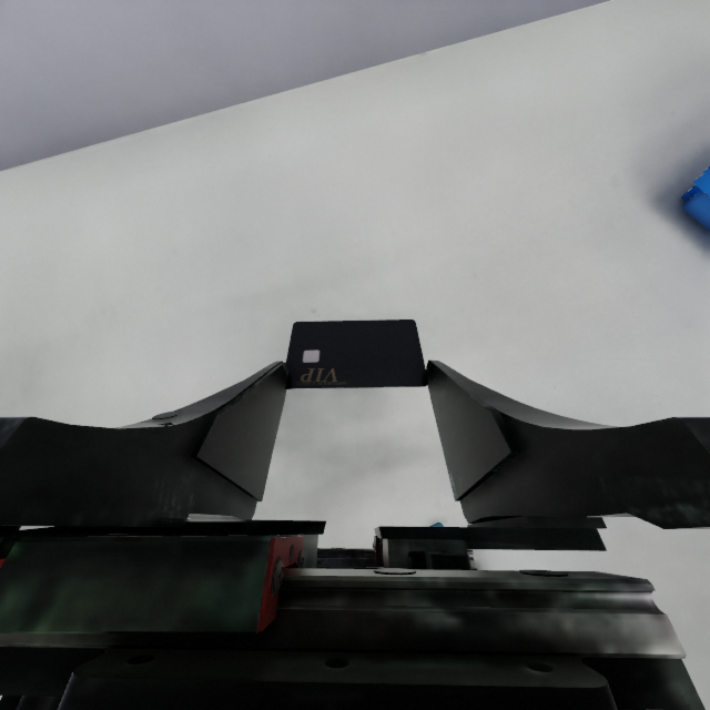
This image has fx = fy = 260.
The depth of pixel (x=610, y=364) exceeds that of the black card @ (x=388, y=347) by 8.0 cm.
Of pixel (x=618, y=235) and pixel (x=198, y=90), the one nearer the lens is pixel (x=618, y=235).
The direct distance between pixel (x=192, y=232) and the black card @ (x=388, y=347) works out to 28.0 cm.
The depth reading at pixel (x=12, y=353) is 28.3 cm.
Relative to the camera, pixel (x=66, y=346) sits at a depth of 28.1 cm.
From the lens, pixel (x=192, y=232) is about 29.8 cm away.
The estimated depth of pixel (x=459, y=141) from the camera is 30.0 cm.
